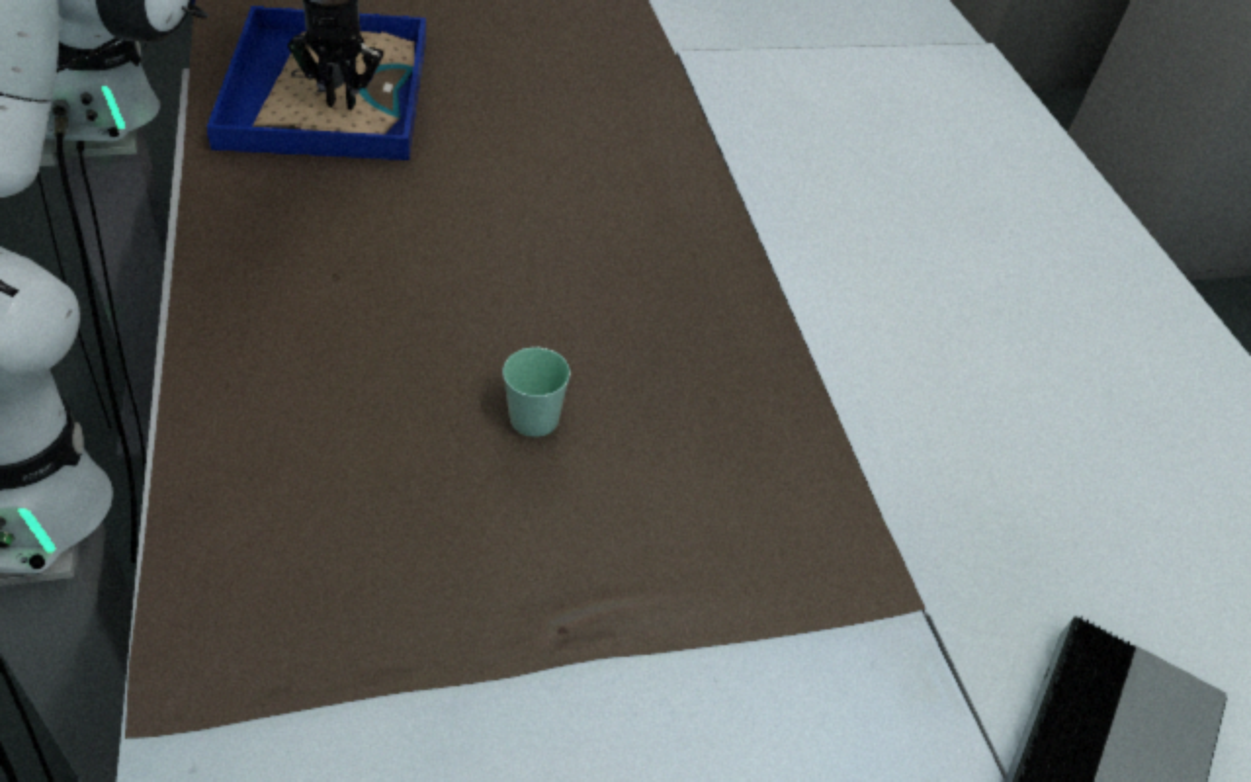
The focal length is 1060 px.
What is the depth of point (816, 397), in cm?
133.9
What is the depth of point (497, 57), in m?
1.812
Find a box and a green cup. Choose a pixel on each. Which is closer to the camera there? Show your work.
Box: pixel (241, 112), depth: about 162.3 cm
Green cup: pixel (544, 374), depth: about 125.7 cm
Depths: 125.7 < 162.3
Closer to the camera: green cup
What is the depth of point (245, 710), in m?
0.993
